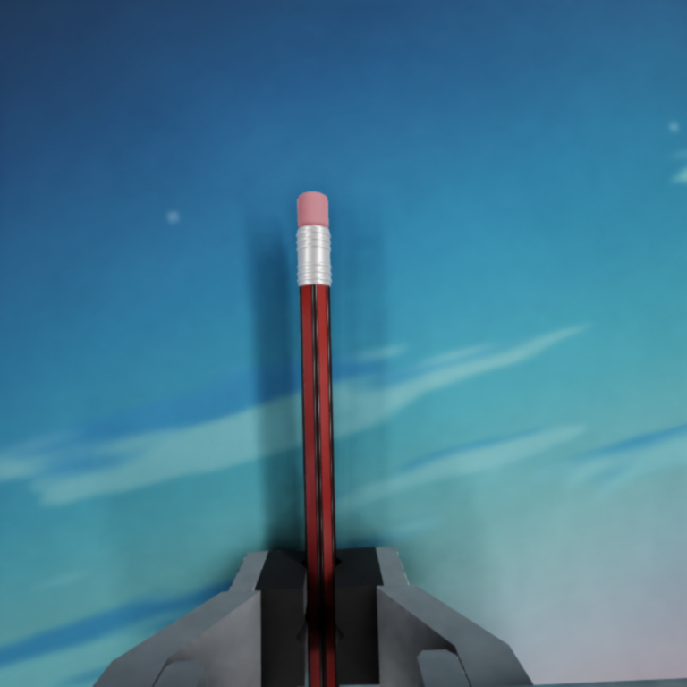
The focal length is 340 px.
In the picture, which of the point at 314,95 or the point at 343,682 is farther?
the point at 314,95

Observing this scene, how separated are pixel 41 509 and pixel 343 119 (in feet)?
0.40

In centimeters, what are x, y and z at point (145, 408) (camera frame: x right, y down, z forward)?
(-4.9, 1.6, 8.4)

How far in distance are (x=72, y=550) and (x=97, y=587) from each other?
0.01 m

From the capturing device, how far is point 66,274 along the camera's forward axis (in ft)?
0.28

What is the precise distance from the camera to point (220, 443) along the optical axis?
0.08 metres

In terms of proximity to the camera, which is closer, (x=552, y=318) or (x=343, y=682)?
(x=343, y=682)

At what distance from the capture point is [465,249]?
90 mm

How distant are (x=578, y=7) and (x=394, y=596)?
0.506 ft

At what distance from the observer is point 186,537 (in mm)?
83

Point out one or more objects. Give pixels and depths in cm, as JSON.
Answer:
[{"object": "pencil", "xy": [315, 512], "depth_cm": 7.1}]

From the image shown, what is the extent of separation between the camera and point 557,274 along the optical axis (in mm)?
90

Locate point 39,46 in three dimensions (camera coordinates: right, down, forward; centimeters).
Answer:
(-7.7, -7.5, 8.6)

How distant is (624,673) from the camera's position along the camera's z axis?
88mm

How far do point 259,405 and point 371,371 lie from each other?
30 mm

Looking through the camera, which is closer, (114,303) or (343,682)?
(343,682)

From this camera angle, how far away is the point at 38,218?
0.08 metres

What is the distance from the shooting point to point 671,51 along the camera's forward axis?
0.10m
